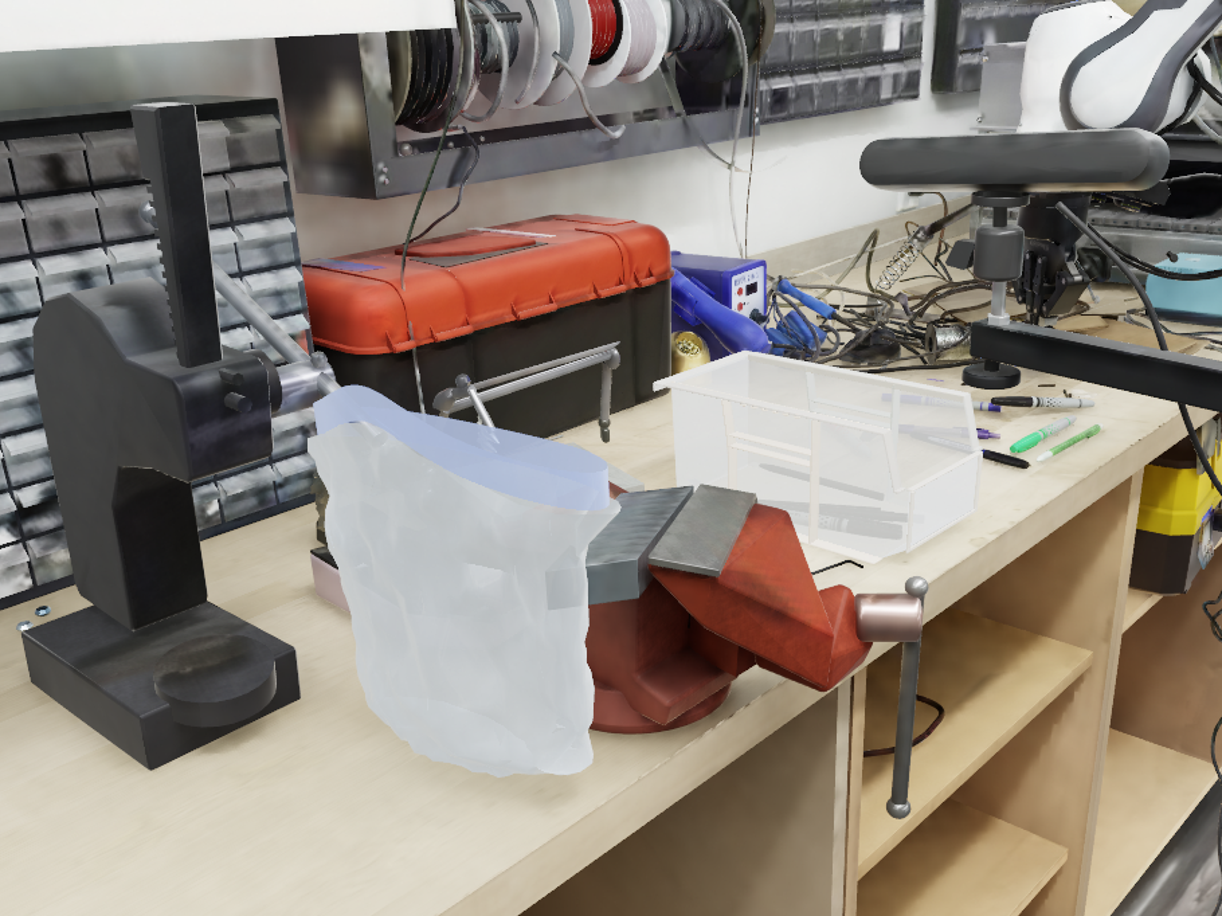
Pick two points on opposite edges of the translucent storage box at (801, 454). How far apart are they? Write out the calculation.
Physical size ≈ 29.1 cm
Opposite edges: (674, 430), (978, 489)
Size in the image = √((978 - 674)² + (489 - 430)²) = 310 px
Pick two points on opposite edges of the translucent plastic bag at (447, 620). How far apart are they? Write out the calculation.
Physical size ≈ 22.2 cm
Opposite edges: (432, 759), (470, 423)
Size in the image = √((470 - 432)² + (759 - 423)²) = 338 px
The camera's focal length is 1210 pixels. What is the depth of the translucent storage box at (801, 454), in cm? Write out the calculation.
Depth = focal length · physical size / size in the image = 1210 · 29.1 / 310 = 113.6 cm
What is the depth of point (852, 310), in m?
1.887
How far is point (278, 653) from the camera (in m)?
0.862
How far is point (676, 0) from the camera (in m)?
1.480
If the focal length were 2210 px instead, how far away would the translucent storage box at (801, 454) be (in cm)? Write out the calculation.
Depth = focal length · physical size / size in the image = 2210 · 29.1 / 310 = 207.5 cm
